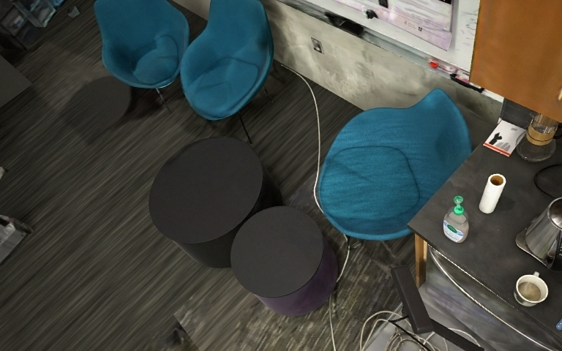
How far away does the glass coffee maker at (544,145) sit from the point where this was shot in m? About 1.49 m
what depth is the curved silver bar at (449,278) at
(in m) About 1.52 m
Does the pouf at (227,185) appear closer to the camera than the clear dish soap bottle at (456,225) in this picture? No
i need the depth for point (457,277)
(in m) About 1.57 m
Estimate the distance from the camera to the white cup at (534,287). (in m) About 1.32 m
